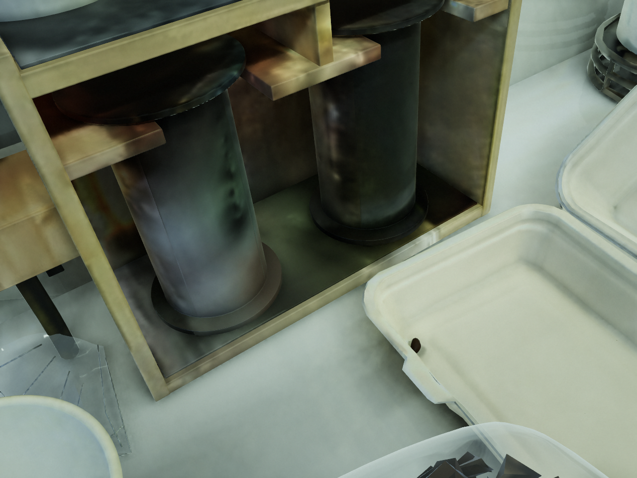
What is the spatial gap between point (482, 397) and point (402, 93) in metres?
0.171

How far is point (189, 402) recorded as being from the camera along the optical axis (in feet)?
1.028

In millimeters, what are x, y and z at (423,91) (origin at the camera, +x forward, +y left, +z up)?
(397, -74, 104)

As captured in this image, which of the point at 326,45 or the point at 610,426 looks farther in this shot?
the point at 610,426

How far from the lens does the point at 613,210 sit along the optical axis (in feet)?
1.256

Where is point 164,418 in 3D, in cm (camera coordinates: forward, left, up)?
(30.7, 8.3, -9.7)

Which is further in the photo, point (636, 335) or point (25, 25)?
point (636, 335)

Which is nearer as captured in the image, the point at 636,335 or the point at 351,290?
the point at 636,335

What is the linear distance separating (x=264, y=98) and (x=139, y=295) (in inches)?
6.01

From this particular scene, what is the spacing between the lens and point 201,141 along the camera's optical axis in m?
0.262

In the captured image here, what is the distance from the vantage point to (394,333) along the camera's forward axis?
11.54 inches

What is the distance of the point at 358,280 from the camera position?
0.361 m

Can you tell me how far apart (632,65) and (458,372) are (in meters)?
0.332

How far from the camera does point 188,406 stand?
311mm

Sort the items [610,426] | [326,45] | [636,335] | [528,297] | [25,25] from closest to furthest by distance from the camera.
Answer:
[25,25]
[326,45]
[610,426]
[636,335]
[528,297]

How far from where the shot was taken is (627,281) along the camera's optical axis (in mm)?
314

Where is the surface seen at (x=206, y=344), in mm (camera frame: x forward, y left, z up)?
(328, 65, -61)

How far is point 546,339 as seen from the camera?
0.320m

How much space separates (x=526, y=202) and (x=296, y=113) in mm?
179

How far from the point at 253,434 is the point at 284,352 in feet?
0.175

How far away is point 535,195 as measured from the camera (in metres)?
0.419

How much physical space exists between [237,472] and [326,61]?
203 millimetres

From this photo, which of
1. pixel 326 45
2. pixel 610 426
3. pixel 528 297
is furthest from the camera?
pixel 528 297
